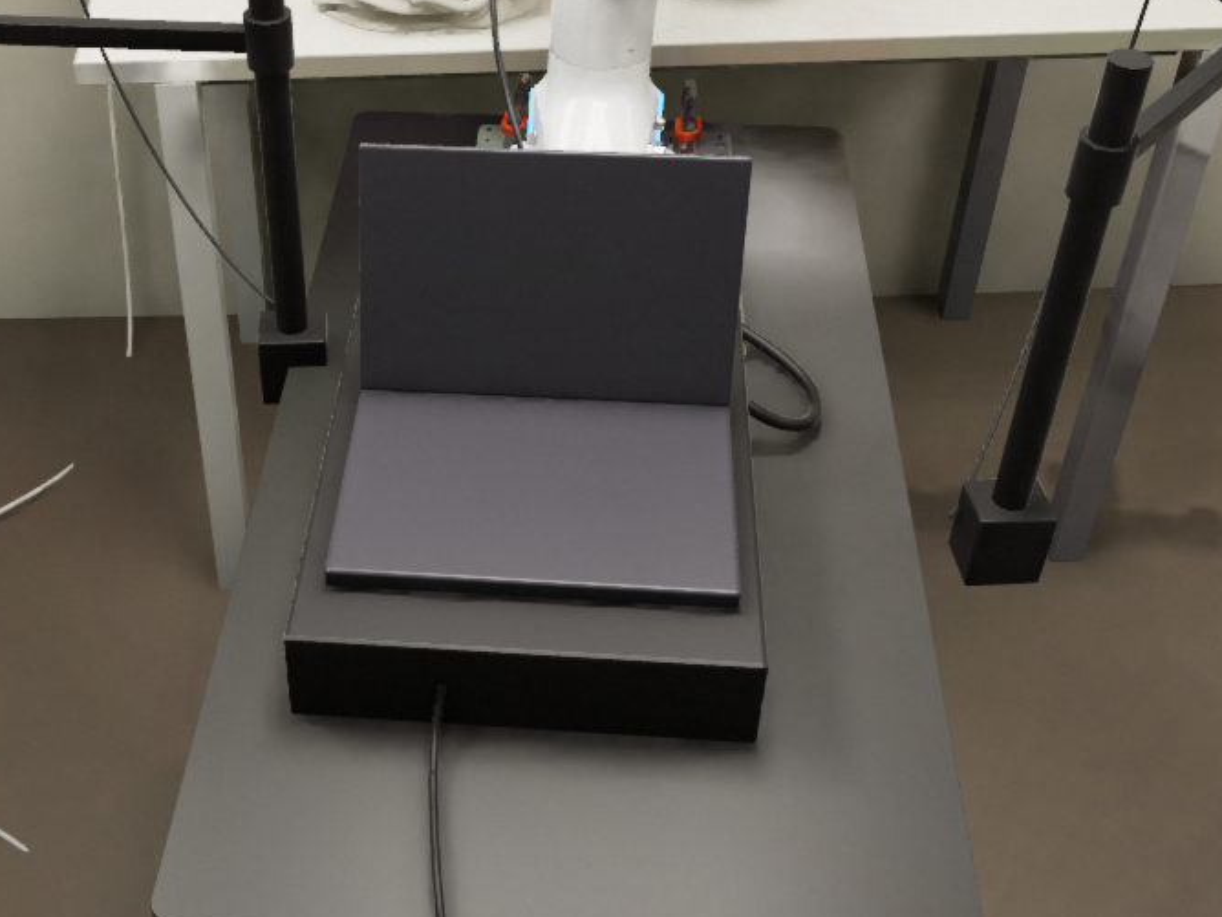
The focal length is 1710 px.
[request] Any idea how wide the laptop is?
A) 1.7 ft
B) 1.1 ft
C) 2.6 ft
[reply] B
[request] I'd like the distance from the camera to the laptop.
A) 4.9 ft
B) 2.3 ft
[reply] A
